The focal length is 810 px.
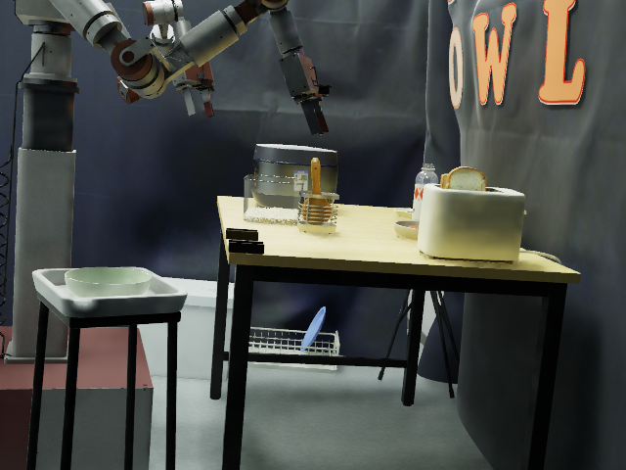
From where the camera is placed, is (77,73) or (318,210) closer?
(318,210)

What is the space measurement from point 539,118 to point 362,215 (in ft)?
2.214

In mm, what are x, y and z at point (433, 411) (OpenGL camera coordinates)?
(448, -654, -2998)

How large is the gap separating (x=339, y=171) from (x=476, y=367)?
40.81 inches

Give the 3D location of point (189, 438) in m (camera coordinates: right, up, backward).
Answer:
(-0.393, -0.644, -2.567)

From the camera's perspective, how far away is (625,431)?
5.468ft

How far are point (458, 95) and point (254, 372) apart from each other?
53.30 inches

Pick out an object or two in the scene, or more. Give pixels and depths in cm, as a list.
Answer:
- bread slice (463, 177): 183.2 cm
- white toaster (498, 238): 183.6 cm
- white container (55, 283): 156.0 cm
- silver wire utensil holder (303, 227): 209.7 cm

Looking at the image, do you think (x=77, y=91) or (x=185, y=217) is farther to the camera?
(x=185, y=217)

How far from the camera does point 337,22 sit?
3270 mm

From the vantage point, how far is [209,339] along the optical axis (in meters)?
3.106

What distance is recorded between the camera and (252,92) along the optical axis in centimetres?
321.3

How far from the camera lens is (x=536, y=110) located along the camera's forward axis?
2.199m

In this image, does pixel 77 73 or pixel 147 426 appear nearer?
pixel 147 426

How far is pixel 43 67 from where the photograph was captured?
2.098m

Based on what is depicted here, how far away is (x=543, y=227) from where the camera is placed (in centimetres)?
214.6

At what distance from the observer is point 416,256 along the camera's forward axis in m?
1.878

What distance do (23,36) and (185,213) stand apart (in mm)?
911
